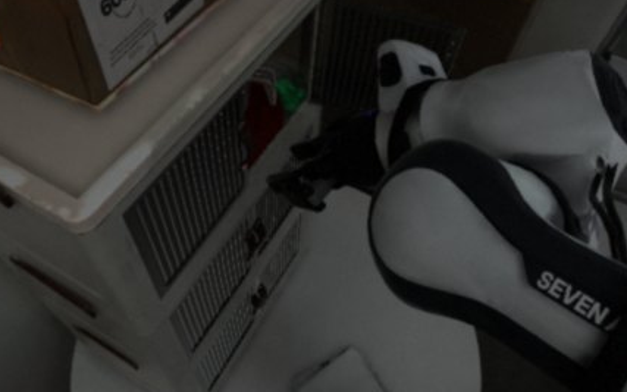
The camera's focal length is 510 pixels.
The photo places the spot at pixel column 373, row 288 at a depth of fifty inches.
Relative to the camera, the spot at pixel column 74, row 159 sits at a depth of eighteen inches.
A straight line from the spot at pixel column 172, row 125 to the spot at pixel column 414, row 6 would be forty-eight inches long.
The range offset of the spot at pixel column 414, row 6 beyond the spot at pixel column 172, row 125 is forty inches.
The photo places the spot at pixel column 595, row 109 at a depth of twelve inches.
